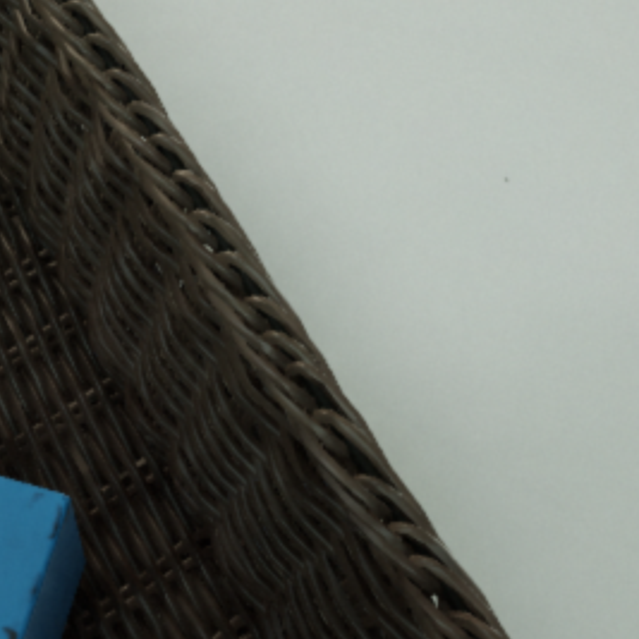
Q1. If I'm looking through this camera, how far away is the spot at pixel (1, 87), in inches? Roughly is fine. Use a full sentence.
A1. The spot at pixel (1, 87) has a depth from the camera of 12 inches.

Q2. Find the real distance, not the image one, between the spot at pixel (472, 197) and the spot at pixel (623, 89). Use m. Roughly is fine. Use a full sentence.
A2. Measured point to point, the spot at pixel (472, 197) and the spot at pixel (623, 89) are 0.08 metres apart.

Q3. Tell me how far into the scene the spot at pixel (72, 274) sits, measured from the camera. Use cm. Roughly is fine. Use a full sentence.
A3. The distance from the camera to the spot at pixel (72, 274) is 31 centimetres.

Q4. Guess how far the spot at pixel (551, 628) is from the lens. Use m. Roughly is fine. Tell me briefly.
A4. The spot at pixel (551, 628) sits 0.33 metres from the camera.

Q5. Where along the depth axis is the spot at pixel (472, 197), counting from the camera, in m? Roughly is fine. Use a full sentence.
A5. Relative to the camera, the spot at pixel (472, 197) sits at a depth of 0.39 metres.

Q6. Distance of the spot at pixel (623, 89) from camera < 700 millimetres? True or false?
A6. true

